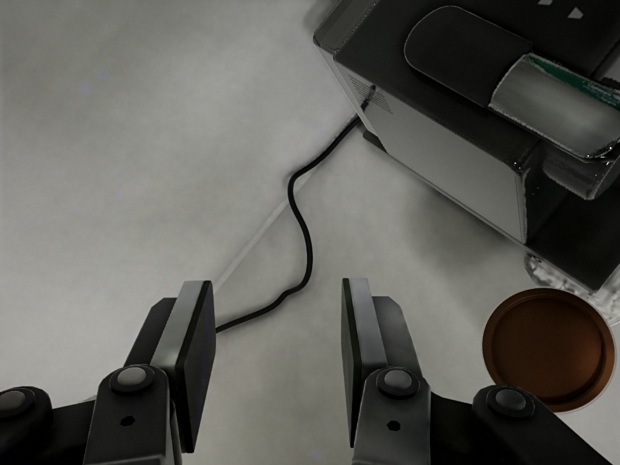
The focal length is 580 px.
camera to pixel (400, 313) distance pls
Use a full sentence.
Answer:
Pixel (400, 313) is at a depth of 13.4 cm.
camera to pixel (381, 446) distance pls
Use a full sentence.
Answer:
The photo places pixel (381, 446) at a depth of 8.9 cm.
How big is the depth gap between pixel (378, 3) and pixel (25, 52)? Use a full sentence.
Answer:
The camera's distance to pixel (378, 3) is greater than its distance to pixel (25, 52) by 9.6 cm.
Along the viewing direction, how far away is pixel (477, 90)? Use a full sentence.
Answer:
As far as I can tell, pixel (477, 90) is 41.7 cm from the camera.
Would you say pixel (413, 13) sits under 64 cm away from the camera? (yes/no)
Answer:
Yes
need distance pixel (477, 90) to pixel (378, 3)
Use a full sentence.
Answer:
The Euclidean distance from pixel (477, 90) to pixel (378, 3) measures 12.9 cm.
